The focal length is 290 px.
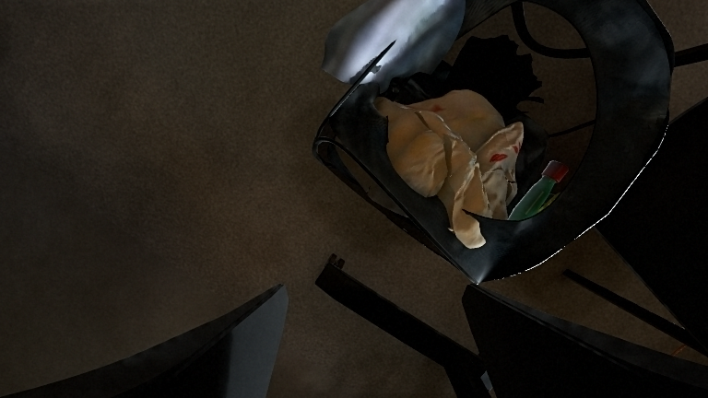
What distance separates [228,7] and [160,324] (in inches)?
40.86

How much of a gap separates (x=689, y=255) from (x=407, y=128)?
0.476 metres

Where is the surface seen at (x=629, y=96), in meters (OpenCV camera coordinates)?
(0.326, -0.122, 0.340)

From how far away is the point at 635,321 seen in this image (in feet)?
3.148

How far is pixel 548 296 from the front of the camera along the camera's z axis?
950mm

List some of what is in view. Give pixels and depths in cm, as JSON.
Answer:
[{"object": "black cloth", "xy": [500, 71], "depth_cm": 51.8}, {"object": "bottle", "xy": [542, 188], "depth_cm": 50.5}]

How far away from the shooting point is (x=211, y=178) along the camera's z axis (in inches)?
35.63

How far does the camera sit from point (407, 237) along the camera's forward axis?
0.926 m

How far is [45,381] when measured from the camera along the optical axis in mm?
1015

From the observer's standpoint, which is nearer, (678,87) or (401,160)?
(401,160)

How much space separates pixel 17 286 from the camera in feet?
3.164

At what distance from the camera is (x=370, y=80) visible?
357 mm

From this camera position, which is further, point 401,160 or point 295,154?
point 295,154

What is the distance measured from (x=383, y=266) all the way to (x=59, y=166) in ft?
3.535

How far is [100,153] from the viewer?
897 millimetres

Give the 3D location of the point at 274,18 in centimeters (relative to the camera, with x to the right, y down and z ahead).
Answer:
(-23.2, -52.5, 83.6)

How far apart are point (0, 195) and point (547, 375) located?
1456 millimetres
